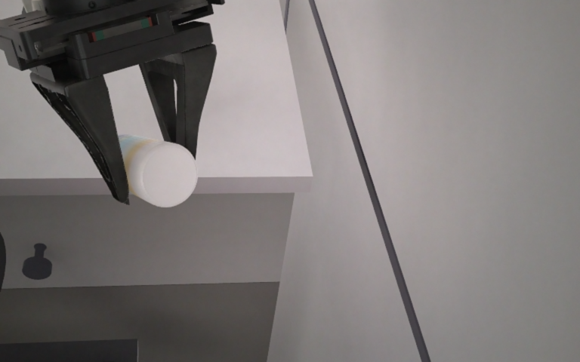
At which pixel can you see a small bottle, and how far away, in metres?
[161,179], 0.390 metres

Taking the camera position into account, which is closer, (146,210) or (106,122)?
(106,122)

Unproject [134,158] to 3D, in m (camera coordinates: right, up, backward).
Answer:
(-0.078, 0.011, -0.393)

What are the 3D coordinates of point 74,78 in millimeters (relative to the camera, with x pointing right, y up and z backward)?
(-100, 48, -363)

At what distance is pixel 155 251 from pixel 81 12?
0.316 m

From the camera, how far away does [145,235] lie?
62.6 cm

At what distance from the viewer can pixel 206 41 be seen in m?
0.381

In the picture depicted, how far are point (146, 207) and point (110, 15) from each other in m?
0.268

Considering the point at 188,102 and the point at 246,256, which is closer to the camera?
the point at 188,102

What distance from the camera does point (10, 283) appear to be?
25.67 inches

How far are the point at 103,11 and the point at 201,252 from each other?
0.327 meters

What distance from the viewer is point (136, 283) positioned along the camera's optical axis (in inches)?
26.39

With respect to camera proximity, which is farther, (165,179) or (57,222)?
(57,222)

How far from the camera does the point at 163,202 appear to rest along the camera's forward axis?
392 millimetres

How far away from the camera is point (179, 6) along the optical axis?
0.378m

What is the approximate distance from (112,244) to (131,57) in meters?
0.298

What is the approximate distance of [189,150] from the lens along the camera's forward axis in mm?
412

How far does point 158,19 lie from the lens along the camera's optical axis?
36.5 centimetres
